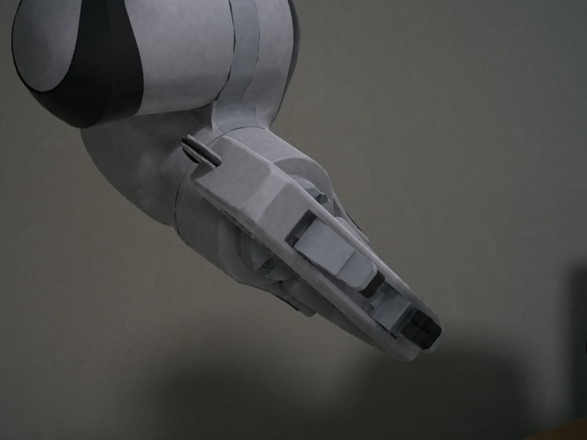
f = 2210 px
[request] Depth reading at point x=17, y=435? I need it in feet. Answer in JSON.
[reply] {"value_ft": 7.5}
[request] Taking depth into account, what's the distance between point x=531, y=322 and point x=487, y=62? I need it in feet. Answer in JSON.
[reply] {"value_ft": 1.4}
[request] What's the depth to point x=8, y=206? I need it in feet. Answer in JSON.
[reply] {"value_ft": 8.4}
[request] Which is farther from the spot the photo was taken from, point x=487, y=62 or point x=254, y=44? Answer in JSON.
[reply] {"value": "point x=487, y=62"}
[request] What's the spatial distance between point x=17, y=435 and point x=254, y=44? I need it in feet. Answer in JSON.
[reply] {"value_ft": 3.4}
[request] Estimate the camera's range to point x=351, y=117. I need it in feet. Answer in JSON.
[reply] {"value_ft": 8.7}
